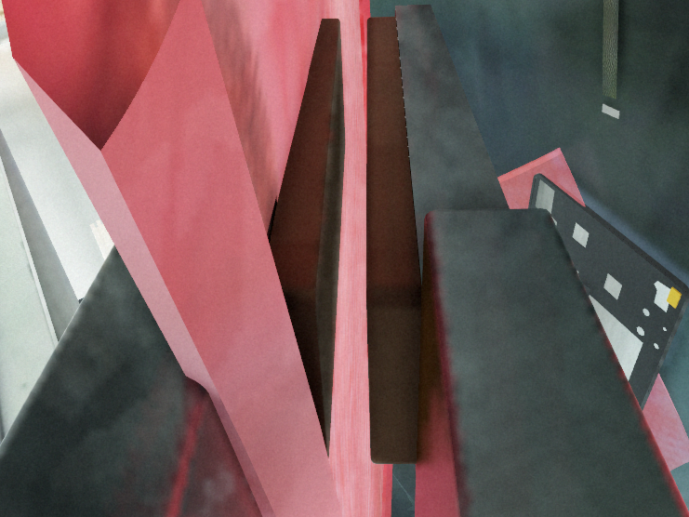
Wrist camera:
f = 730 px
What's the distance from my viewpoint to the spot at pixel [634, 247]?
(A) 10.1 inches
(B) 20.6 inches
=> (B)
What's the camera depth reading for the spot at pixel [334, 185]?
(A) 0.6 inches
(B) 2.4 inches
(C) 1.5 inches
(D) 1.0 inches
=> (B)
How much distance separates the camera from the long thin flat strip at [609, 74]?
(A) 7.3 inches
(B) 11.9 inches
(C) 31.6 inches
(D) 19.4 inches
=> (D)
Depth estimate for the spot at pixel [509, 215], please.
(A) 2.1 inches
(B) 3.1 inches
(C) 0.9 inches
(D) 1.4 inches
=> (D)
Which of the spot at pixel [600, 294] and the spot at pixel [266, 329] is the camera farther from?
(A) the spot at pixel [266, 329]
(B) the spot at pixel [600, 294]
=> (B)
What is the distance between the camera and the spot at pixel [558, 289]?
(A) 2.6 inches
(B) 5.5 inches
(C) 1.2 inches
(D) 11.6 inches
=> (C)
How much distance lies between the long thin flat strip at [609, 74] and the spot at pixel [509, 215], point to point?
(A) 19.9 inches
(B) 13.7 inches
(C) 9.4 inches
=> (A)
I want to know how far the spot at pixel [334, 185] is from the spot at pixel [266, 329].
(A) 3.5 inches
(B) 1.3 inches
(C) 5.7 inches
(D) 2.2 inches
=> (B)
